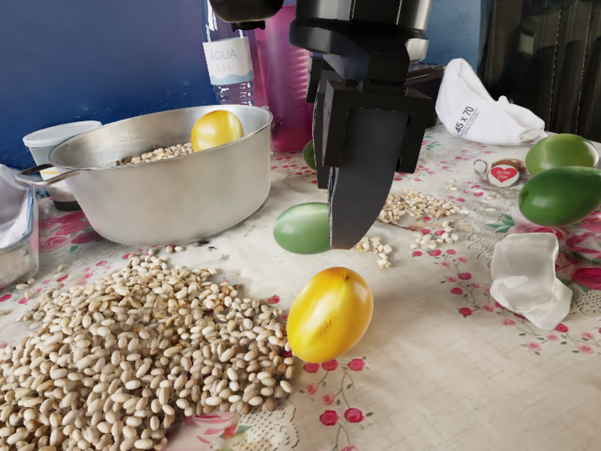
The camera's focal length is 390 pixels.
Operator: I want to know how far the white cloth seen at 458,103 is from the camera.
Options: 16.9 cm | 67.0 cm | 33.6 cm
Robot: 67.0 cm
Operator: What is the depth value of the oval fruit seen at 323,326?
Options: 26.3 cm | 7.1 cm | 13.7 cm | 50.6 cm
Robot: 26.3 cm
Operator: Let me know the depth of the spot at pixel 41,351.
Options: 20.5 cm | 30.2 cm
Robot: 30.2 cm
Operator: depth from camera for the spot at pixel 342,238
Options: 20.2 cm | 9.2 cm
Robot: 20.2 cm
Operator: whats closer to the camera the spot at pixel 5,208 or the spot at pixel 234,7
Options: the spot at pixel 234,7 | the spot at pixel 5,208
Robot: the spot at pixel 234,7
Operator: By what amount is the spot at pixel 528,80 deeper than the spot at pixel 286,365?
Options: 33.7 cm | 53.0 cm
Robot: 53.0 cm
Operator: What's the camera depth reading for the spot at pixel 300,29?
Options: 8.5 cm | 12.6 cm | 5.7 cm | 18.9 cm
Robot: 18.9 cm
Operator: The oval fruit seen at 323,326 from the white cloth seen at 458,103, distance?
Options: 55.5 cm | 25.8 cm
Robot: 55.5 cm
